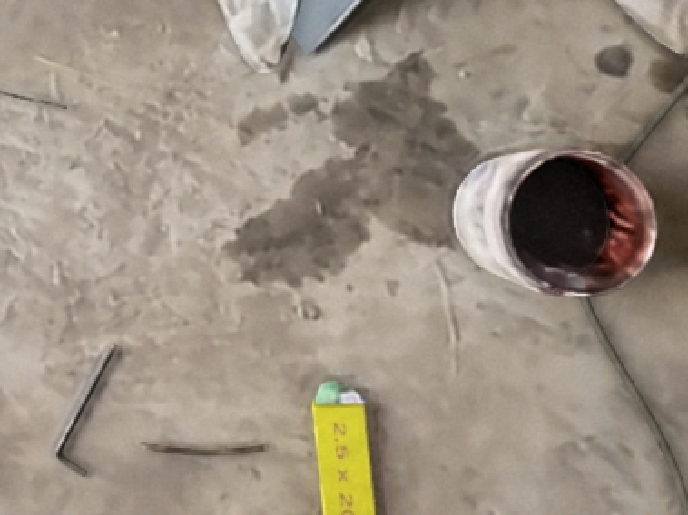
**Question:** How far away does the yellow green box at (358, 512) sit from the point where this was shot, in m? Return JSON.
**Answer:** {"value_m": 0.503}

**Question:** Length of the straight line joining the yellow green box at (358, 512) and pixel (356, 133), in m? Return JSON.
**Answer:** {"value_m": 0.282}

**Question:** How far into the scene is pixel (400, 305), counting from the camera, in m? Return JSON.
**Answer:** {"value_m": 0.508}

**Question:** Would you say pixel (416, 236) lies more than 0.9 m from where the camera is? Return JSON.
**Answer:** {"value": false}

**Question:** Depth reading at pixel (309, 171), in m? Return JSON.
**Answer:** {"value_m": 0.485}

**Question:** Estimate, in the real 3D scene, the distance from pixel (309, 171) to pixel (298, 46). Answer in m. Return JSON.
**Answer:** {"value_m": 0.102}

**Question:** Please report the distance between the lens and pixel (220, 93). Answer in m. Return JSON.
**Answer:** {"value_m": 0.467}

